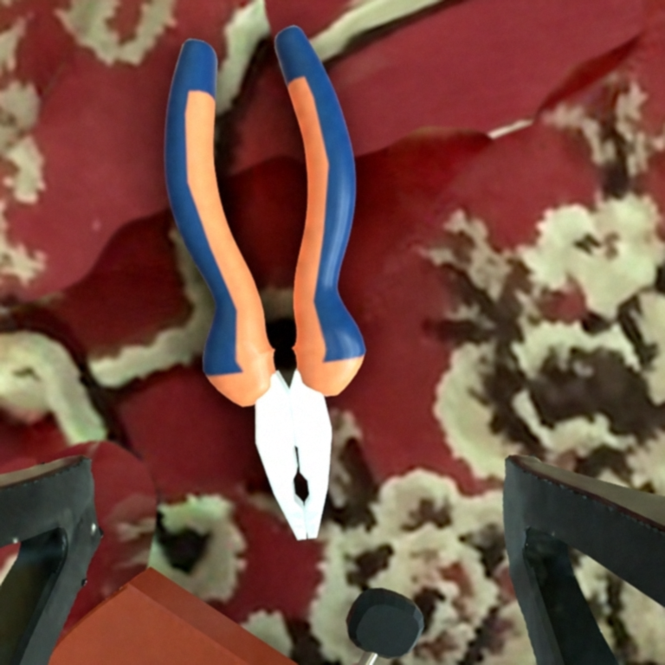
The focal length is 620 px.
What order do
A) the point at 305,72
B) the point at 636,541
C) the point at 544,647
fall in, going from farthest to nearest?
the point at 305,72
the point at 544,647
the point at 636,541

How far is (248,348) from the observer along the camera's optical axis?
7.38 inches

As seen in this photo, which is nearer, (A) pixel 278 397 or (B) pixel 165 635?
(B) pixel 165 635

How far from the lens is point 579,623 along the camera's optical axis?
88 mm

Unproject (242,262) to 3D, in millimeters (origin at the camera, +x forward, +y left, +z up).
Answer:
(193, 28, 22)

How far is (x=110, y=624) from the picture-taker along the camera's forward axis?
0.15 m

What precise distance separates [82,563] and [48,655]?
0.01 m

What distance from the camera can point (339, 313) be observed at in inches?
7.42

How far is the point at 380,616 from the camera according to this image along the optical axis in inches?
6.17

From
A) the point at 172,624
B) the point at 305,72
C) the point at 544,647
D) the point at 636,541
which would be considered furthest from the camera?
the point at 305,72

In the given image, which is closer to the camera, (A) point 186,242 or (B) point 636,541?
(B) point 636,541

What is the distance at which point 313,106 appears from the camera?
0.603 ft

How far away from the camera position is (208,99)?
0.618 feet

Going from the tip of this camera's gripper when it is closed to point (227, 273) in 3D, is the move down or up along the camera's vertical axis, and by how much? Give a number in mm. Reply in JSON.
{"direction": "up", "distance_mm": 46}

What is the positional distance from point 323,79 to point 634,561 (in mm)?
160

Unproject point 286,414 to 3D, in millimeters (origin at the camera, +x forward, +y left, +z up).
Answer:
(193, 14, -26)

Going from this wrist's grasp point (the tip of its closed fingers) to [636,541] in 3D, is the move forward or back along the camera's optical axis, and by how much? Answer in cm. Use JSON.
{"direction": "back", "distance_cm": 4.5}

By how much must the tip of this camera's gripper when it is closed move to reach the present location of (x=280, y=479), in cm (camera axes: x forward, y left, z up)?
(8.5, 1.0, -1.8)

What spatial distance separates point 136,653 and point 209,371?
0.08 m

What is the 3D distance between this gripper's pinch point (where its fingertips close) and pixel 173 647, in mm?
71

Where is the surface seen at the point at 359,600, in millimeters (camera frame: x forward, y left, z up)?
(158, -7, -69)

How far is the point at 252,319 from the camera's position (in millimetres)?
189

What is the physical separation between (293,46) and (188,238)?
65mm

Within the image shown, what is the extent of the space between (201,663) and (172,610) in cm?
1.4

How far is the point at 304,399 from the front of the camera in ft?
0.63

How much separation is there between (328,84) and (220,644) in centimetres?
15.7
